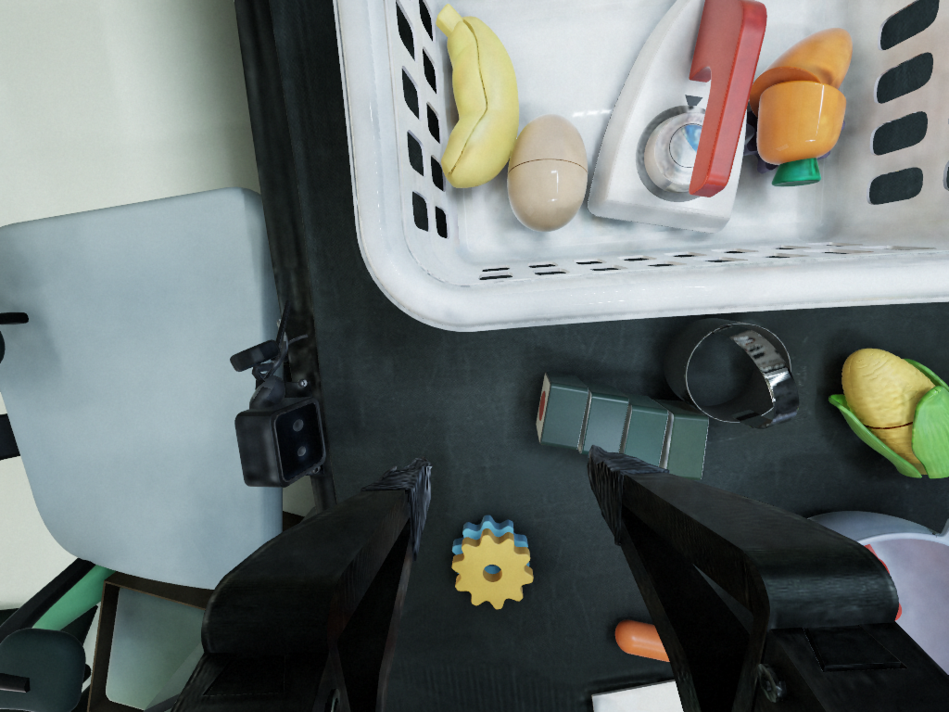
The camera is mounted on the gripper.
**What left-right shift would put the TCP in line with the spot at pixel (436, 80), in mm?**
Maybe 30 millimetres to the left.

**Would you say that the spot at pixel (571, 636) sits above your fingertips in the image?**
Nope.

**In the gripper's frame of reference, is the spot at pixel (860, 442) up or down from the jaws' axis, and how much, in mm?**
Move the gripper 69 millimetres down.

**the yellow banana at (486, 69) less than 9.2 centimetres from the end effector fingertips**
nope

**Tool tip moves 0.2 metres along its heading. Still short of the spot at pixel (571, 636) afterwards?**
nope

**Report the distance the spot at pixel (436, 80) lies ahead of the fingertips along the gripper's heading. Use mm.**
155 millimetres.

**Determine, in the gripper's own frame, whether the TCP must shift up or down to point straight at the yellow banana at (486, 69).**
You'd move up.

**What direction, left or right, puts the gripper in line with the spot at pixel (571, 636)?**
For the spot at pixel (571, 636), it's right.

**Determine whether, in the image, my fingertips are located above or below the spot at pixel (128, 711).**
The fingertips appear above the spot at pixel (128, 711) in the image.

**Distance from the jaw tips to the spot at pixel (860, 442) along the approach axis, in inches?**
That'd be 5 inches.

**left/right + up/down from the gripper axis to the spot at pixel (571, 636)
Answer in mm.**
The gripper should go 58 millimetres to the right and 216 millimetres down.

